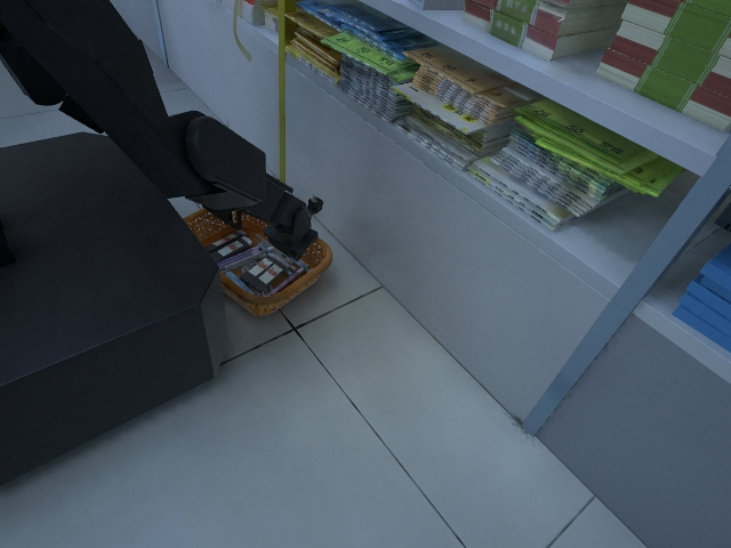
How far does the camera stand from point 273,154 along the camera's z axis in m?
1.38

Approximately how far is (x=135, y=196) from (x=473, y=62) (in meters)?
0.68

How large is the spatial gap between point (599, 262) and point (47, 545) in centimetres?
90.2

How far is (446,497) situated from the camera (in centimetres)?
79.7

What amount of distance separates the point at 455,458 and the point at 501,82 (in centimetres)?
66.3

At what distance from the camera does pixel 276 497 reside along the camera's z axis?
76.6 cm

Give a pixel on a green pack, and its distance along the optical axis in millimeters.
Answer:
(376, 59), 891 millimeters

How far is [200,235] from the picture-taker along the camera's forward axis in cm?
114.4

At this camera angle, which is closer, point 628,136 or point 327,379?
point 628,136

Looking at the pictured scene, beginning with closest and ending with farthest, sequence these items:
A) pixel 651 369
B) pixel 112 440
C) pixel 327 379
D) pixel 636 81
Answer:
pixel 636 81 < pixel 651 369 < pixel 112 440 < pixel 327 379

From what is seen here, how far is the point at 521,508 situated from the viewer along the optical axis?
0.80 meters

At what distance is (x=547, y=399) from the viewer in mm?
826

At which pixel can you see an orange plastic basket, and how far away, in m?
(302, 280), 1.003 m

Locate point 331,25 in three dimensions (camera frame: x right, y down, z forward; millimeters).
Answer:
(-72, -531, 999)

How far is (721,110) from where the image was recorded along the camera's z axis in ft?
1.76

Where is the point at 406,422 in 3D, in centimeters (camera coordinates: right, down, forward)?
(7.7, 28.3, 88.7)

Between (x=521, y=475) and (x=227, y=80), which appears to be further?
(x=227, y=80)

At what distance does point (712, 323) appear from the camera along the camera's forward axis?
584mm

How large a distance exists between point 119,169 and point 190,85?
94.1cm
